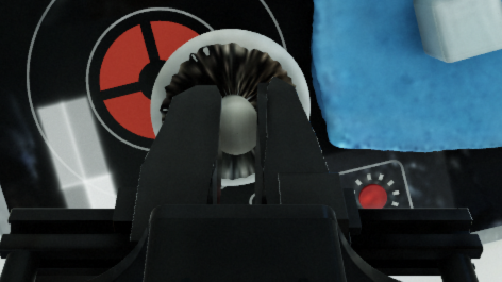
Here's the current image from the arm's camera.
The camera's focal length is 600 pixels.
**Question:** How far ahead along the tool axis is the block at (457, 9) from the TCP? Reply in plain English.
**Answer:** The forward distance from the fingertips along the gripper's pointing direction to the block at (457, 9) is 58 millimetres.

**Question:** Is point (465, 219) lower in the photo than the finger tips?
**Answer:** Yes.

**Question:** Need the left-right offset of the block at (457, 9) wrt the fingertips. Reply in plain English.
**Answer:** The off-center distance of the block at (457, 9) from the gripper centerline is 79 millimetres to the right.

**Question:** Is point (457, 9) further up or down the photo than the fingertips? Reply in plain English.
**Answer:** Point (457, 9) is further up in the photo.

